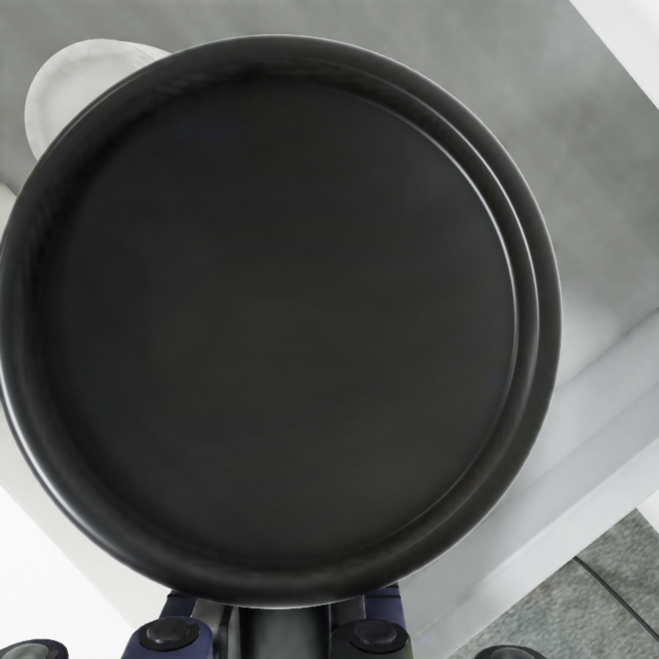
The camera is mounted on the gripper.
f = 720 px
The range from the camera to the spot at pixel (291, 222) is 11 centimetres.
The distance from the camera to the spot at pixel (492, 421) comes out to 11 centimetres.
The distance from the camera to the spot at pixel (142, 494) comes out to 11 centimetres.
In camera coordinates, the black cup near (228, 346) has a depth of 11 centimetres.
